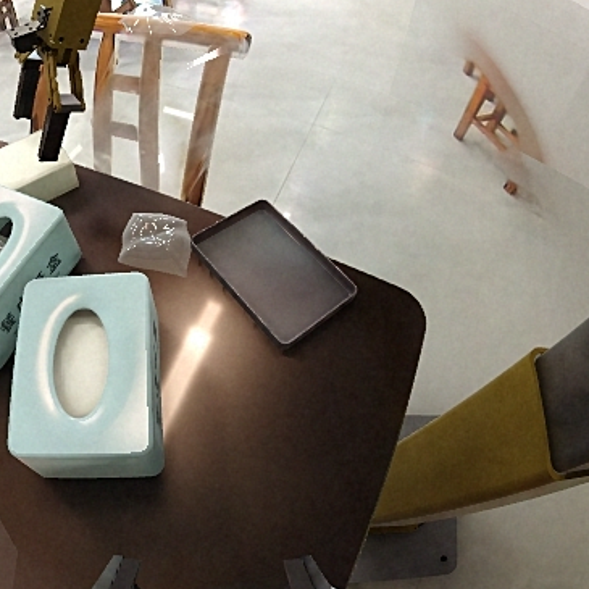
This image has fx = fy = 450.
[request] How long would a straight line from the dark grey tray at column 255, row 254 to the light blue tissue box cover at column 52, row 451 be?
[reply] approx. 28.7 cm
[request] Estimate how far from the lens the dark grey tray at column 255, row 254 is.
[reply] approx. 47.3 cm
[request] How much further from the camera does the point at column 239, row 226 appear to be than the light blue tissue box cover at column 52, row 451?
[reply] approx. 22.7 cm
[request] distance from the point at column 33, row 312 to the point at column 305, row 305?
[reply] approx. 25.7 cm
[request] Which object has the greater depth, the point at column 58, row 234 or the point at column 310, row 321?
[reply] the point at column 310, row 321
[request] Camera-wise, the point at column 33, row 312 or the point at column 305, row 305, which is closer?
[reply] the point at column 33, row 312
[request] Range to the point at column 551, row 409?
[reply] approx. 44.1 cm
